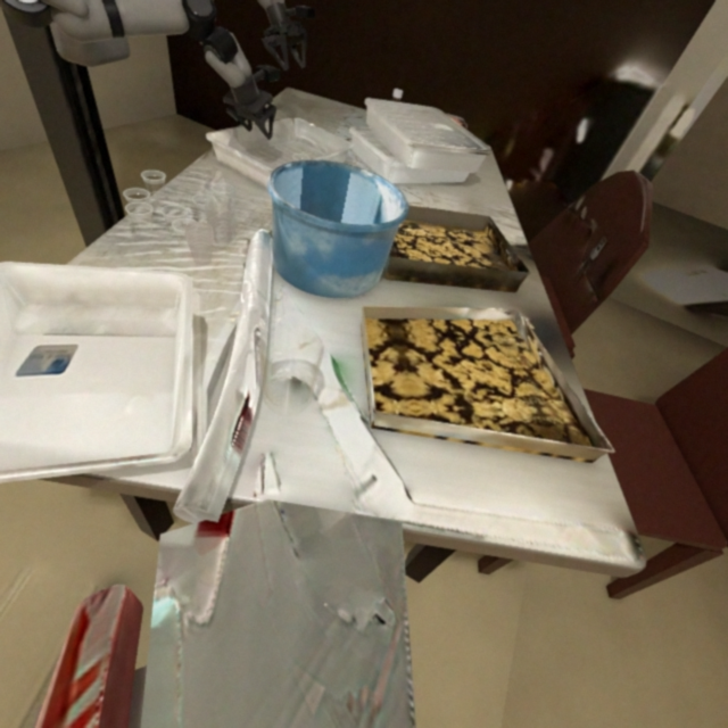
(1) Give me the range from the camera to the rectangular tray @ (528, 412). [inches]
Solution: ~24.3 in.
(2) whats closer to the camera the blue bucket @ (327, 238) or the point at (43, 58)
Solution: The blue bucket @ (327, 238).
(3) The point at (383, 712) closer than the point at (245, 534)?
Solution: Yes.
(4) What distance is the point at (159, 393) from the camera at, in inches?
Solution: ~20.8 in.
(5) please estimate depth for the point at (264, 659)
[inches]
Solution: ~13.7 in.
